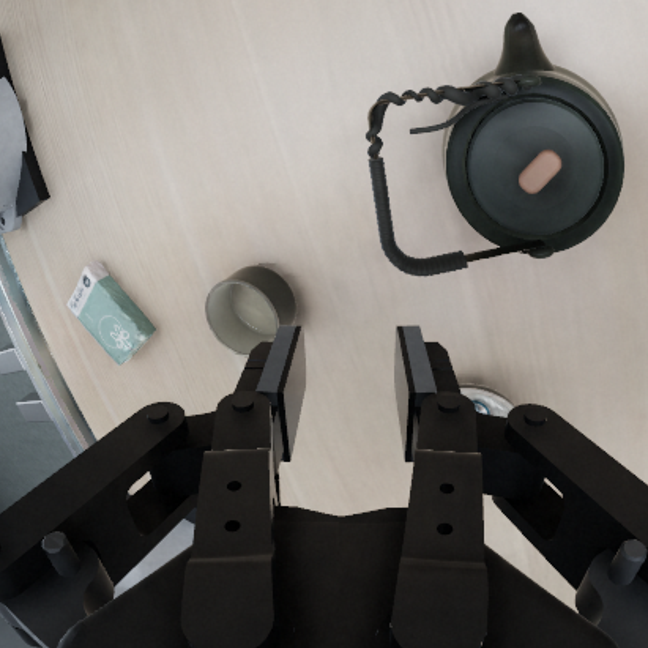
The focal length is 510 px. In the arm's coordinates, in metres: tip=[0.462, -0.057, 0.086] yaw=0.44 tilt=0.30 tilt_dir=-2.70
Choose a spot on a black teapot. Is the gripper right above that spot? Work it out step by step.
Black teapot: pixel (547, 148)
Going straight down, the gripper lands at: (406, 273)
Gap right in the image ≈ 0.055 m
Gap up in the image ≈ 0.054 m
Image right, in the arm's axes = (cos(yaw), sin(yaw)) = (cos(0.44), sin(0.44)) = (0.905, 0.426)
Image up, in the arm's axes = (-sin(yaw), cos(yaw)) = (-0.426, 0.905)
Move = gap right * image right + gap up * image up = 0.055 * (0.905, 0.426) + 0.054 * (-0.426, 0.905) = (0.027, 0.072) m
Target = tip + move = (0.462, -0.057) + (0.027, 0.072) = (0.489, 0.015) m
Length of the move = sqrt(0.027^2 + 0.072^2) = 0.077 m
Lined up (within 0.02 m)? 0.077 >= 0.02, so no
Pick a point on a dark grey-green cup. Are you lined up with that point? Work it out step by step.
Dark grey-green cup: pixel (243, 305)
Going straight down, the gripper lands at: (406, 273)
Gap right in the image ≈ -0.136 m
Gap up in the image ≈ -0.074 m
Image right, in the arm's axes = (cos(yaw), sin(yaw)) = (cos(0.44), sin(0.44)) = (0.905, 0.426)
Image up, in the arm's axes = (-sin(yaw), cos(yaw)) = (-0.426, 0.905)
Move = gap right * image right + gap up * image up = -0.136 * (0.905, 0.426) + (-0.074) * (-0.426, 0.905) = (-0.092, -0.125) m
Target = tip + move = (0.462, -0.057) + (-0.092, -0.125) = (0.370, -0.182) m
Length of the move = sqrt((-0.092)^2 + (-0.125)^2) = 0.155 m
Lined up (within 0.02 m)? 0.155 >= 0.02, so no
